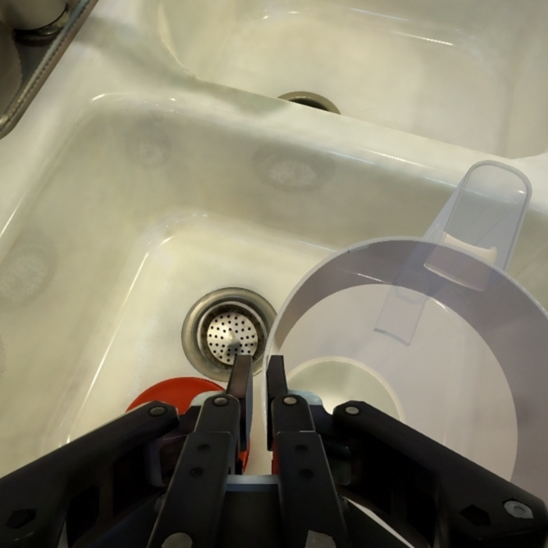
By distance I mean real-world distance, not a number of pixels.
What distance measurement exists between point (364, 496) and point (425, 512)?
0.017 meters

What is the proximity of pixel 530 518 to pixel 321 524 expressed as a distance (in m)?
0.044

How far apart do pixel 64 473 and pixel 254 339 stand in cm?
40.7

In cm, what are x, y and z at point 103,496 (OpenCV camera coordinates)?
(-4.4, 5.8, 10.7)

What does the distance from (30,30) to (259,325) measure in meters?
0.352

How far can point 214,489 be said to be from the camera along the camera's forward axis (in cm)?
8.7

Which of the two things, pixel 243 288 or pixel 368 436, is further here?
pixel 243 288

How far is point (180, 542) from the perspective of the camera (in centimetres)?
7.4

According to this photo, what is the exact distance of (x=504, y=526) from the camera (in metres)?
0.083

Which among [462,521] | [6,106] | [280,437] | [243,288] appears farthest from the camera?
[243,288]

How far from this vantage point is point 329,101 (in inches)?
23.93

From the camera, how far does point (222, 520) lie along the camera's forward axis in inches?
3.44

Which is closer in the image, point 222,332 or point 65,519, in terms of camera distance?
point 65,519

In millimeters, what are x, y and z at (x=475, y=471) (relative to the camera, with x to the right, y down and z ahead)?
(48, 47, 99)

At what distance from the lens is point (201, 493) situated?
86 mm

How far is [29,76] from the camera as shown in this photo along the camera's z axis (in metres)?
0.328

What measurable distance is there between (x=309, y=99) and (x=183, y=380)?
0.438m

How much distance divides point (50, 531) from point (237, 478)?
0.041 metres

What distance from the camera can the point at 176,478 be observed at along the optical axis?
0.091 metres

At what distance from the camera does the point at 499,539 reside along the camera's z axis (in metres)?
0.081

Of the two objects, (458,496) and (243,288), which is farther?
(243,288)

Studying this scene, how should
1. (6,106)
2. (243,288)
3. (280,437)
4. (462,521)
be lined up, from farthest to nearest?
(243,288) > (6,106) > (280,437) > (462,521)

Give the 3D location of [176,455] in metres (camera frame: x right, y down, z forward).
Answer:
(-0.029, 0.053, 0.121)
